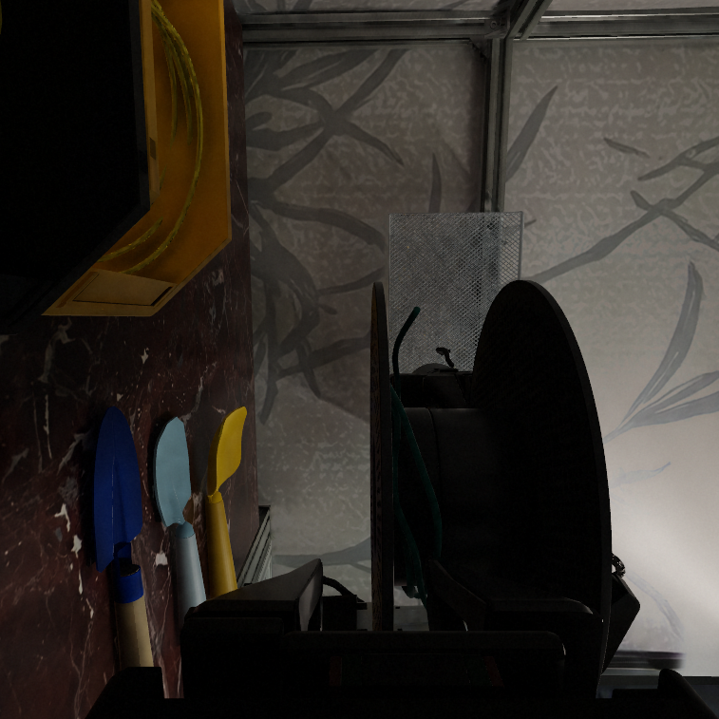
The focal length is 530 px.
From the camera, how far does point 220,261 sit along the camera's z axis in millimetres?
599

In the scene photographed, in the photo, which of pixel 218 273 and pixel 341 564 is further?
pixel 341 564

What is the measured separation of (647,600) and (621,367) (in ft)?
1.39

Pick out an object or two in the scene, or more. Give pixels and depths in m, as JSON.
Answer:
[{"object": "blue trowel", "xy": [120, 482], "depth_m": 0.319}, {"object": "yellow shovel", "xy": [229, 455], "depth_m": 0.537}, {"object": "light blue shovel", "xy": [176, 451], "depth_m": 0.430}]

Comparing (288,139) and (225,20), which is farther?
(288,139)

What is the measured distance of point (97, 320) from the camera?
0.31 meters

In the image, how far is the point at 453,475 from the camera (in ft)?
0.70

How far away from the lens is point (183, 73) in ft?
0.96

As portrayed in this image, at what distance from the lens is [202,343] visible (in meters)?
0.52

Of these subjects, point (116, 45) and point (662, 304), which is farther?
point (662, 304)

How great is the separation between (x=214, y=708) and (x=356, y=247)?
802 mm

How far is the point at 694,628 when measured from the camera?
36.21 inches

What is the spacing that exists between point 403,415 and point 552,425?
5.6 centimetres

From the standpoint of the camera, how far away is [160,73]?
295 mm

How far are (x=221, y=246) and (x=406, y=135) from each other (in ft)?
1.99

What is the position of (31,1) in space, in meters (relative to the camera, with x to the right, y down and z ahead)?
(-0.102, -0.111, 0.175)

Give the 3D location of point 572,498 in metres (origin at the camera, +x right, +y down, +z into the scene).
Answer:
(0.071, 0.047, 0.175)

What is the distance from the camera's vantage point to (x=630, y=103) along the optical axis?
824 millimetres
